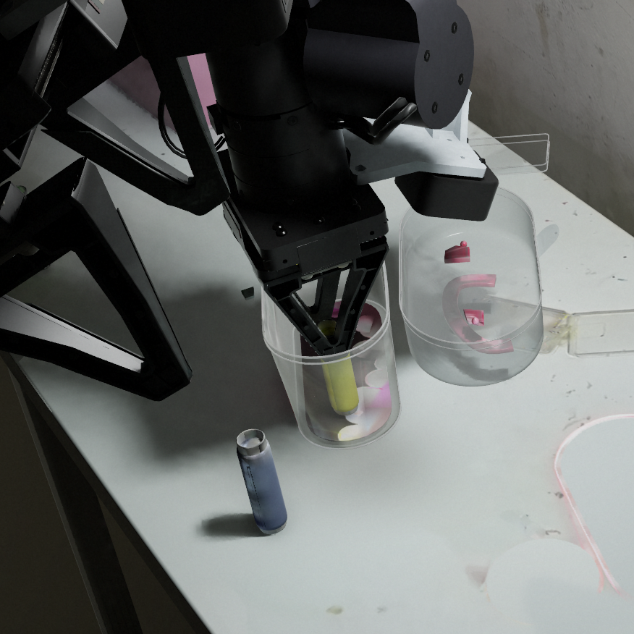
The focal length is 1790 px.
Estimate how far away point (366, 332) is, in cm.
104.5
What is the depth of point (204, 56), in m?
1.237
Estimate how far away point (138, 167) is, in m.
0.596
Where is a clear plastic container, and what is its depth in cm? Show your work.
Pixel: (494, 323)
Edge pixels: (398, 286), (542, 286)
Size in the image = 542 - 398 = 144 px
Physical size ≈ 8.1 cm
Depth = focal length × physical size / size in the image = 1790 × 8.1 / 144 = 100.7 cm
